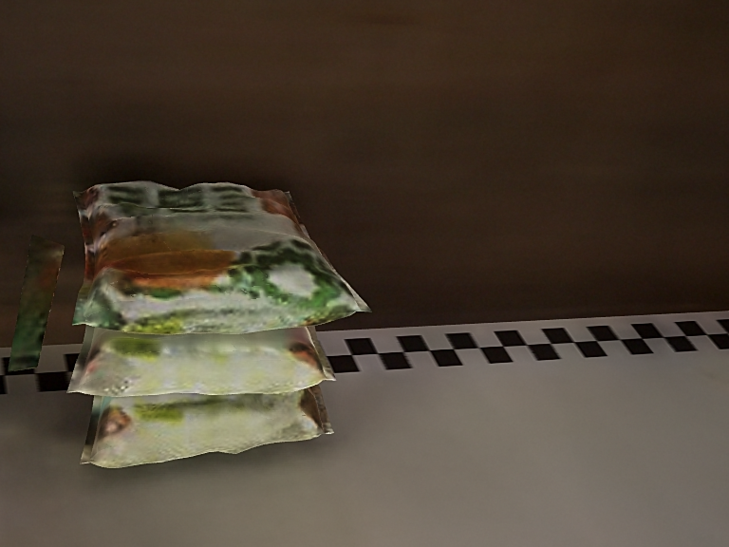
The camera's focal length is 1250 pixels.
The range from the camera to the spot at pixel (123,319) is 464mm.
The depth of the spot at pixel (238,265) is 485mm.
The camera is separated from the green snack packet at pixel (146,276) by 469mm.
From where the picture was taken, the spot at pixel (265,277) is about 486mm away.
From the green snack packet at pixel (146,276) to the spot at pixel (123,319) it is 18mm.
